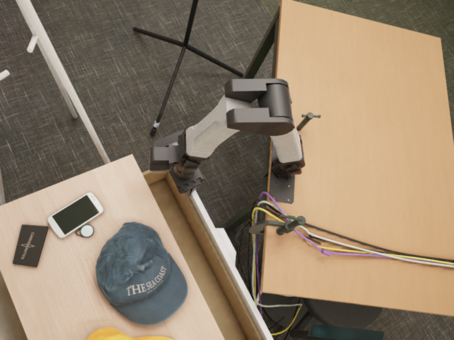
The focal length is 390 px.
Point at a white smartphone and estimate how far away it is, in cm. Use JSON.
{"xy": [72, 214], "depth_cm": 99.6}
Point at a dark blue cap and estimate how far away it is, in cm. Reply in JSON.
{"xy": [130, 271], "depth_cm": 91.4}
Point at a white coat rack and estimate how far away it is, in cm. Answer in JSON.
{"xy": [60, 71], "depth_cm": 88.3}
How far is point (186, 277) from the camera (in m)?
1.02
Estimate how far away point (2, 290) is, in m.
1.16
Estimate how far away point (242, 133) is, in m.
1.97
